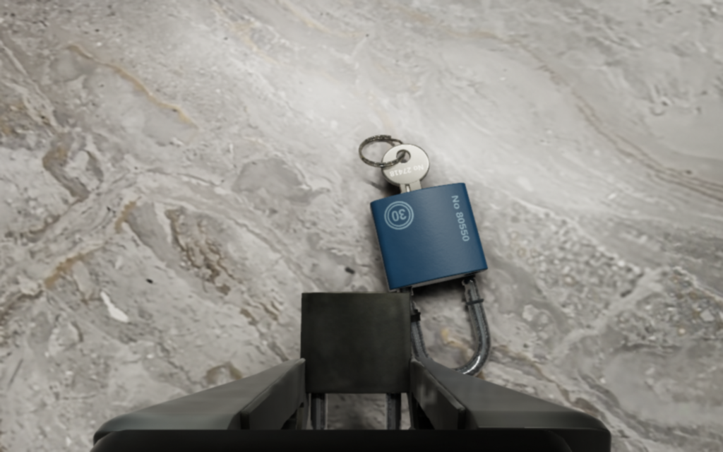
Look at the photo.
- What's the depth of the black padlock at (x=372, y=359) in this frame?
- I'd estimate 15.1 centimetres.
- How far does the key at (x=412, y=173) sit from the blue padlock at (x=431, y=218)?
- Roughly 2.2 centimetres.
- please estimate depth for the blue padlock at (x=431, y=218)
- It's about 19.6 centimetres away.
- Taking 50 centimetres as the threshold, is the key at (x=412, y=173) beyond it from the camera?
- no
- What depth does the camera see the spot at (x=617, y=41) at?
- The camera is 23.3 centimetres from the spot at (x=617, y=41).
- Can you tell how far the spot at (x=25, y=417) is from the camera?
- Its depth is about 19.2 centimetres.
- Tell me the distance from the viewpoint to the spot at (x=716, y=379).
- It's about 20.0 centimetres away.
- The spot at (x=617, y=41) and the black padlock at (x=372, y=359): distance?
- Just about 18.1 centimetres.
